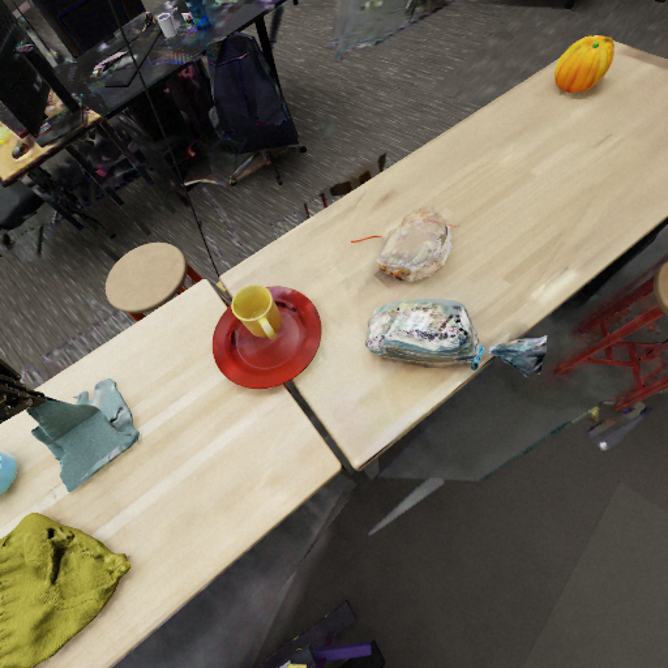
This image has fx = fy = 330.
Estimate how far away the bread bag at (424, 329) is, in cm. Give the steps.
Real span ≈ 21.6 cm
Edges: (368, 321), (477, 337)
Span in pixels = √((477 - 368)² + (337 - 321)²) = 110 px
Distance from the camera = focal length · real span / span in pixels = 330 · 21.6 / 110 = 64.8 cm
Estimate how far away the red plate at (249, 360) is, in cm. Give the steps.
Real span ≈ 25.8 cm
Edges: (216, 363), (319, 314)
Span in pixels = √((319 - 216)² + (363 - 314)²) = 114 px
Distance from the camera = focal length · real span / span in pixels = 330 · 25.8 / 114 = 74.7 cm
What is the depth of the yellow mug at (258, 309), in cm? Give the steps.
Real span ≈ 12.6 cm
Edges: (240, 289), (277, 331)
Span in pixels = √((277 - 240)² + (331 - 289)²) = 56 px
Distance from the camera = focal length · real span / span in pixels = 330 · 12.6 / 56 = 74.2 cm
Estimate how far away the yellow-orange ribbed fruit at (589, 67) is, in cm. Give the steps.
Real span ≈ 13.4 cm
Edges: (569, 47), (601, 79)
Span in pixels = √((601 - 569)² + (79 - 47)²) = 45 px
Distance from the camera = focal length · real span / span in pixels = 330 · 13.4 / 45 = 98.3 cm
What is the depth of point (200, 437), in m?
0.700
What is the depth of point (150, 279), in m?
1.304
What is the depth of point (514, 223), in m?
0.838
